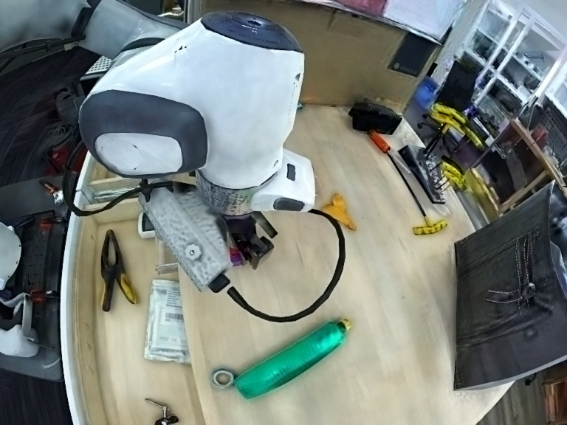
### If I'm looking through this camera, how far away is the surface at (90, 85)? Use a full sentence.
The camera's distance to the surface at (90, 85) comes out to 0.877 m.

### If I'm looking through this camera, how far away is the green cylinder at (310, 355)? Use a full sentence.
The camera's distance to the green cylinder at (310, 355) comes out to 0.339 m.

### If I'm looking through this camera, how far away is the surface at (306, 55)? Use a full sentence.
The camera's distance to the surface at (306, 55) comes out to 0.581 m.

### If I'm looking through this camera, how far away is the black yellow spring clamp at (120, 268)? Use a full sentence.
The camera's distance to the black yellow spring clamp at (120, 268) comes out to 0.489 m.

